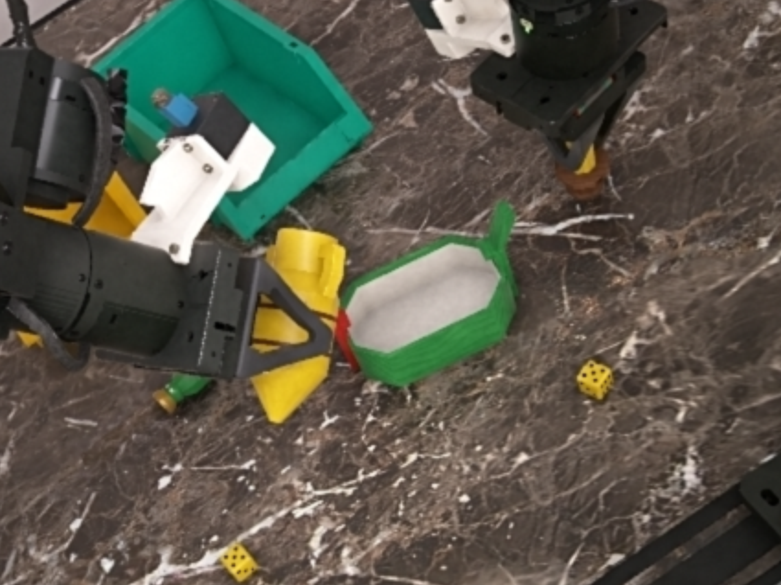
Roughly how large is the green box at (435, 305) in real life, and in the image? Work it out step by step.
Physical size ≈ 11.4 cm
Edges: (345, 355), (508, 266)
Size in pixels = √((508 − 345)² + (355 − 266)²) = 186 px
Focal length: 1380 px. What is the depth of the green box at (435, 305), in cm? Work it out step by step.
Distance = focal length × physical size ÷ size in pixels = 1380 × 11.4 ÷ 186 = 84.6 cm
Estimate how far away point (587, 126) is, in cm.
77.1
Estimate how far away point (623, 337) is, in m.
0.82
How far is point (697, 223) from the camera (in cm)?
84.9
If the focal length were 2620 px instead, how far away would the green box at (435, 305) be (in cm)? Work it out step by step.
Distance = focal length × physical size ÷ size in pixels = 2620 × 11.4 ÷ 186 = 160.6 cm
